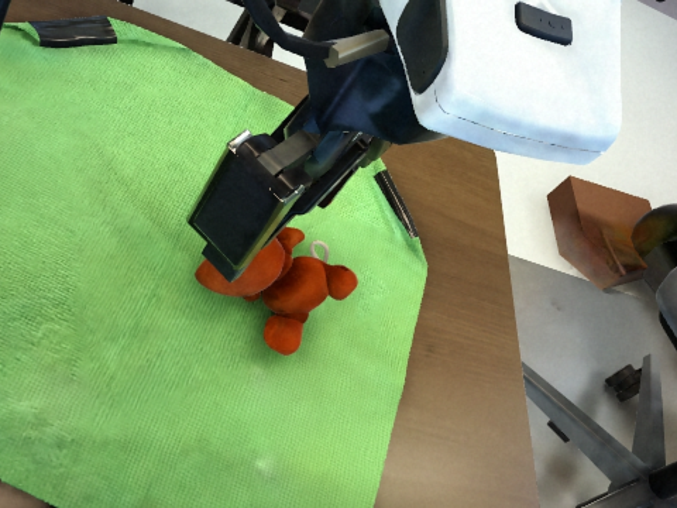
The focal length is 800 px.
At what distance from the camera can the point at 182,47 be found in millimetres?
516

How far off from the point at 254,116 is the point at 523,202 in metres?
1.359

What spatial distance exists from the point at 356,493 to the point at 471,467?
79 mm

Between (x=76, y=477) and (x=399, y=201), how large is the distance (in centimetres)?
26.8

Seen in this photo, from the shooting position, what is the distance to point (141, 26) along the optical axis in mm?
517

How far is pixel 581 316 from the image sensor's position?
167.7 cm

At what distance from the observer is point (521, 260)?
1685mm

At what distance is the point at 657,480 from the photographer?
4.080 feet

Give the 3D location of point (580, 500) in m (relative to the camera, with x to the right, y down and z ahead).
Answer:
(0.424, 0.432, 1.414)

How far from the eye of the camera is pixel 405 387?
463 millimetres

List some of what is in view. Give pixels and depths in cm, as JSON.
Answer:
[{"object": "reddish-brown plush toy", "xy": [296, 282], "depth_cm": 42.1}]

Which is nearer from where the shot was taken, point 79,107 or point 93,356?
point 93,356

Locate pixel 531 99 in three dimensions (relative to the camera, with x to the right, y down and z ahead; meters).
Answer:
(0.055, -0.044, 0.231)

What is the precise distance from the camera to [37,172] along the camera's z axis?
0.425 metres

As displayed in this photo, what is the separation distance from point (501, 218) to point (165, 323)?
27.3 centimetres

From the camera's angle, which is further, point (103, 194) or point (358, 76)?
point (103, 194)

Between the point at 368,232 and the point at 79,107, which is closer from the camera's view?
the point at 79,107

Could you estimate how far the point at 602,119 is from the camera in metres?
0.244
